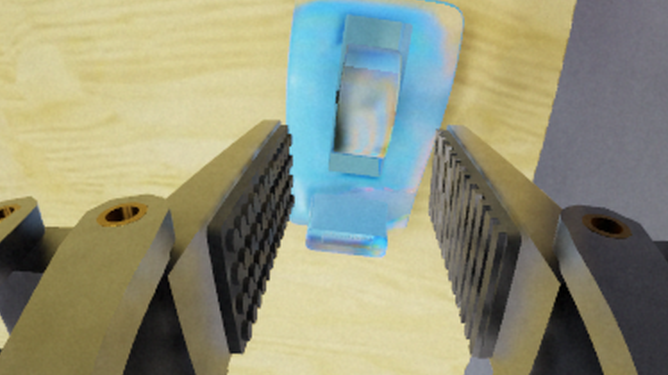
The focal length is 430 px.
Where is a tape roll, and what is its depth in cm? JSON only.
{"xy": [359, 81], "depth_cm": 12.5}
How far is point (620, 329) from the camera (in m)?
0.028
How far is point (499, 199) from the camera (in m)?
0.062
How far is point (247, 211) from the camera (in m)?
0.060
